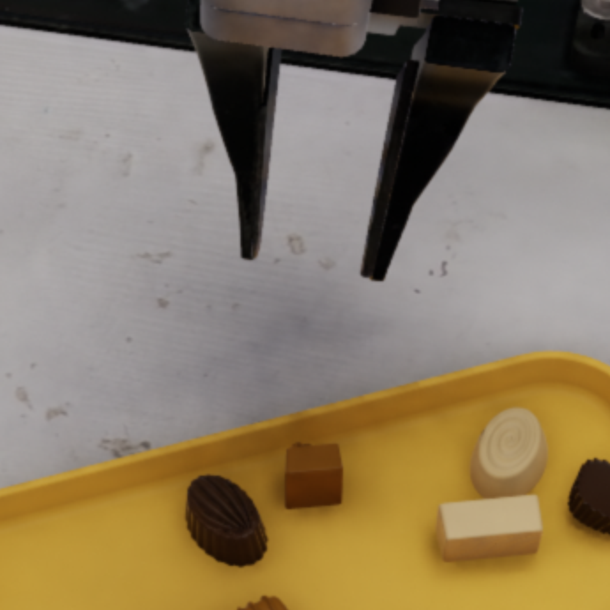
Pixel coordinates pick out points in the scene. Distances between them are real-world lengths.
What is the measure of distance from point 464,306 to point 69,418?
0.167 meters

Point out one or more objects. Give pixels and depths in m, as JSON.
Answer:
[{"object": "brown chocolate", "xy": [315, 469], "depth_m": 0.633}, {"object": "white oval chocolate", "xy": [510, 435], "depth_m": 0.655}]

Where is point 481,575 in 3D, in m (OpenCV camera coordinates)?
(0.064, 0.098, 0.631)

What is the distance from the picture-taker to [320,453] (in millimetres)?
639

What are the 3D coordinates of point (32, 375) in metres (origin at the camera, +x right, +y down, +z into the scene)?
(-0.110, 0.029, 0.698)

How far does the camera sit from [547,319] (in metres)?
0.712

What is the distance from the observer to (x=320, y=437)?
0.669 metres

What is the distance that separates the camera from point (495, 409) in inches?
26.74

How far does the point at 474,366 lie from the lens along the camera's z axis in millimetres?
677

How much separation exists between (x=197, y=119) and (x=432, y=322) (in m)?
0.157

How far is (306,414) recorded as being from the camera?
66.3cm

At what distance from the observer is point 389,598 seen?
2.053 feet

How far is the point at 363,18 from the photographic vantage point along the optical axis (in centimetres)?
42.5
